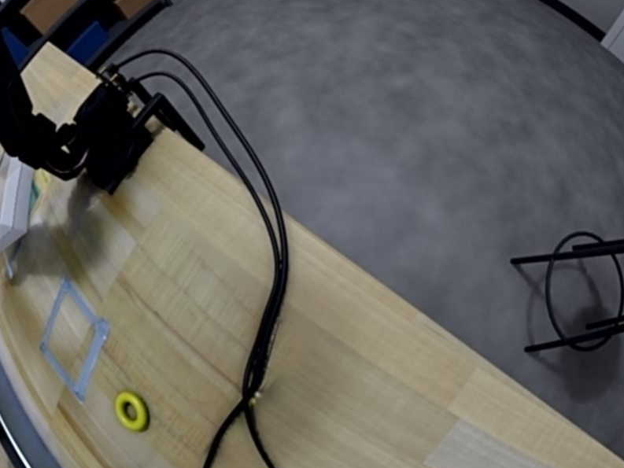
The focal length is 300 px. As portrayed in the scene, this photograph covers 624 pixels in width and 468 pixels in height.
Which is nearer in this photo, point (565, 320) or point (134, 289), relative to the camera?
point (134, 289)

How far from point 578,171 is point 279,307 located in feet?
4.975

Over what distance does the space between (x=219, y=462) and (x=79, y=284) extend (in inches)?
9.39

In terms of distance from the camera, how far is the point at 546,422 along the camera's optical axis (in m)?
0.172

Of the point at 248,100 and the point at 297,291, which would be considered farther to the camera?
the point at 248,100

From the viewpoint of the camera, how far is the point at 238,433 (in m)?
0.209

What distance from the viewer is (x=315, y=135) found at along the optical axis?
1.194 meters

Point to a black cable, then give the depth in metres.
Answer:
[190,94], 0.270 metres

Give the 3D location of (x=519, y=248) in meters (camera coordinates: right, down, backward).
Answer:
(0.786, 0.047, -0.961)

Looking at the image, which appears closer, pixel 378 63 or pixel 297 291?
pixel 297 291

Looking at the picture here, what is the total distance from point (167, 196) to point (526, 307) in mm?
1165

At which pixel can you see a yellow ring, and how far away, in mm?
[142, 421], 211 mm

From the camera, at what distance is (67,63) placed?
418 mm

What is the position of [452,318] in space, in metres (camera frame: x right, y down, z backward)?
(0.484, 0.288, -0.937)

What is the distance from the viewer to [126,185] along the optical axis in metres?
0.290

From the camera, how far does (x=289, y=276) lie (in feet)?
0.785

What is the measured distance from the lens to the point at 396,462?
0.187 metres

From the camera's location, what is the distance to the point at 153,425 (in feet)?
0.716

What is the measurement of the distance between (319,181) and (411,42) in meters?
0.936
